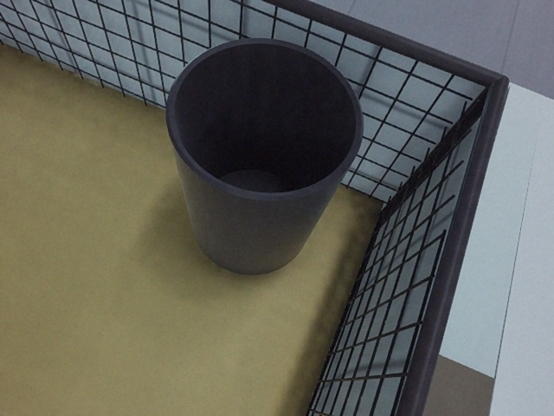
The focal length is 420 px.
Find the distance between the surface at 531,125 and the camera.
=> 0.461 m
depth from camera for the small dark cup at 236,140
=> 0.189 m
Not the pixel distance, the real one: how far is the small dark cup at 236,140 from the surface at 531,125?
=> 0.406 m
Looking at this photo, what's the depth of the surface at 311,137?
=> 0.172 m
